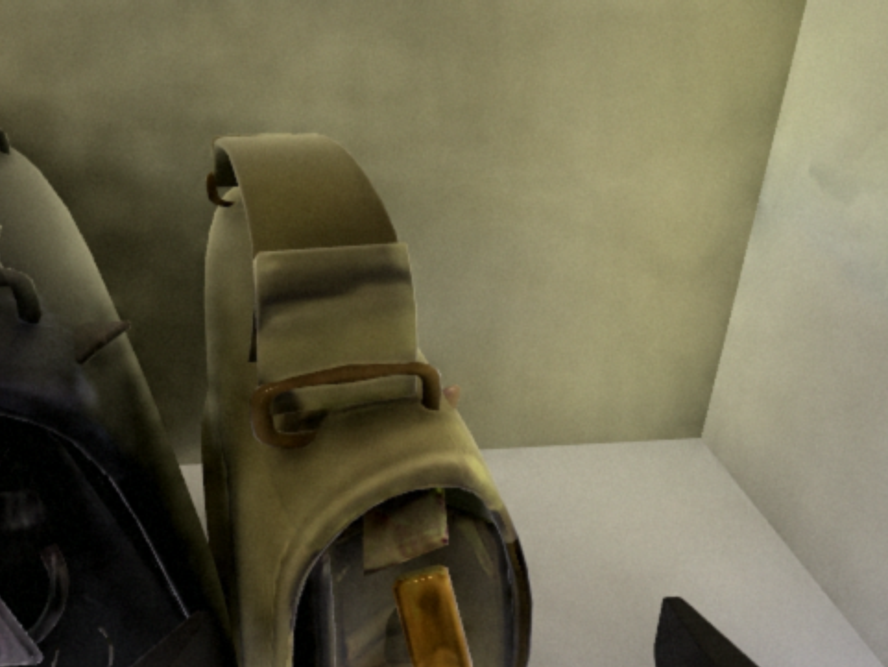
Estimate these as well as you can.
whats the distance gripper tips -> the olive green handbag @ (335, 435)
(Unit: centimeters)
3.9 centimetres
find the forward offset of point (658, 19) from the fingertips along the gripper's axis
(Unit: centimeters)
23.7 centimetres
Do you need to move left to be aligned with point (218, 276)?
Yes
